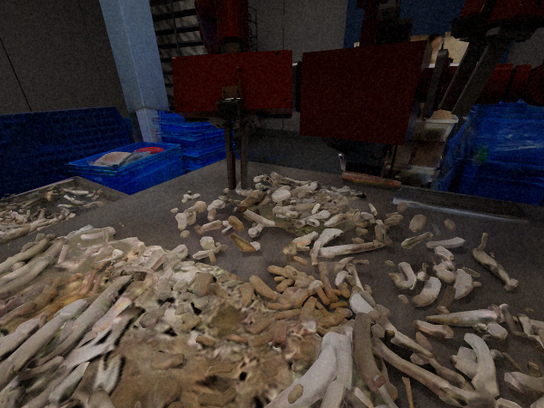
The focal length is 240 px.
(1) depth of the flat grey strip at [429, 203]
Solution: 16.7 inches
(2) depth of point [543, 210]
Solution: 15.7 inches
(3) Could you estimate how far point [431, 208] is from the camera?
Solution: 16.1 inches
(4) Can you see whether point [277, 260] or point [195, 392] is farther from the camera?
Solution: Point [277, 260]
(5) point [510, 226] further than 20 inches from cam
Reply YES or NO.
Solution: NO
